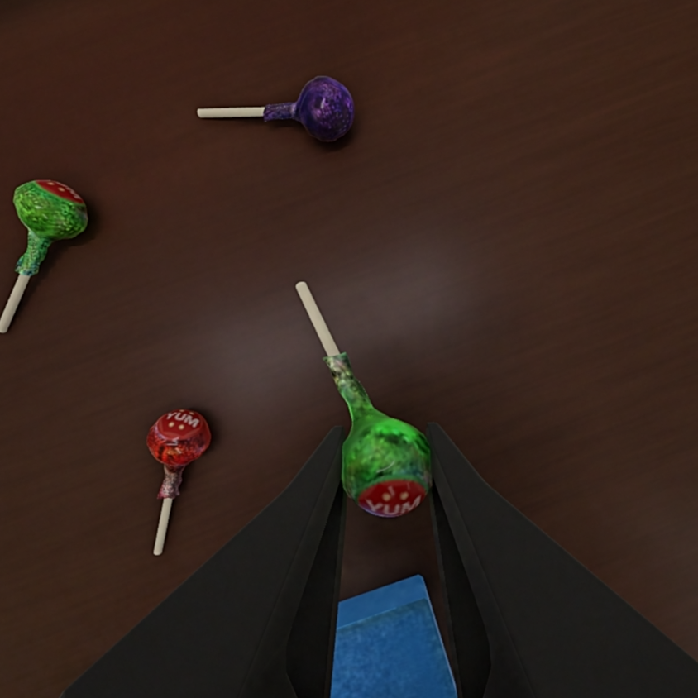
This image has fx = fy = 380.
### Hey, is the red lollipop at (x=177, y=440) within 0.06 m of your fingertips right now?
Nope

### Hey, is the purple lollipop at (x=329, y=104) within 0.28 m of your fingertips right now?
Yep

